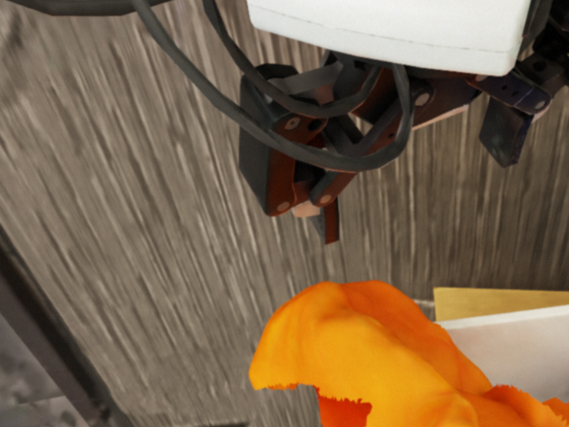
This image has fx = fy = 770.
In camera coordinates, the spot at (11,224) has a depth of seventy centimetres.
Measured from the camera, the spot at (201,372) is ninety-five centimetres away.
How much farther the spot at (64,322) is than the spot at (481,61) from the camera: sixty-six centimetres.
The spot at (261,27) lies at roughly eighteen centimetres from the camera.
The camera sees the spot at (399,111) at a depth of twenty-eight centimetres.
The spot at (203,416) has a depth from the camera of one hundred four centimetres.
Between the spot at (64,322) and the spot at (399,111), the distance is sixty-four centimetres.
